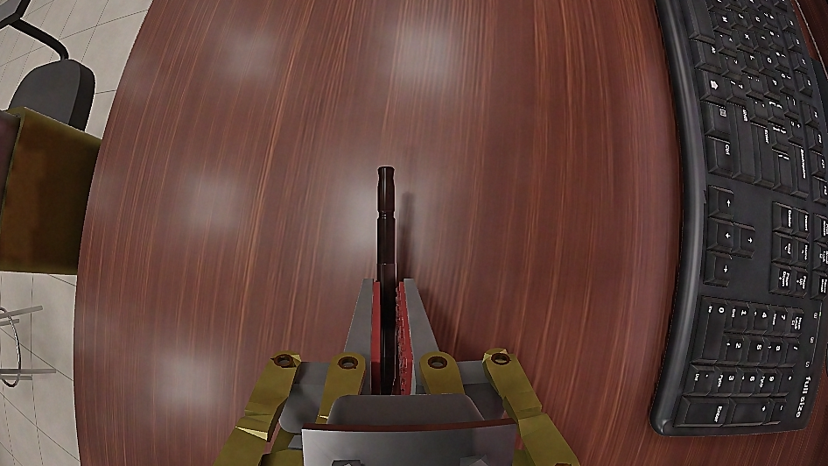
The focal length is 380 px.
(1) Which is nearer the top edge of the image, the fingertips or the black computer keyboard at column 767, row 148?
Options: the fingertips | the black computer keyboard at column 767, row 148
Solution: the black computer keyboard at column 767, row 148
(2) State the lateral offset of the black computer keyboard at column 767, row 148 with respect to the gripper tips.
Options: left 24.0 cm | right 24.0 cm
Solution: right 24.0 cm
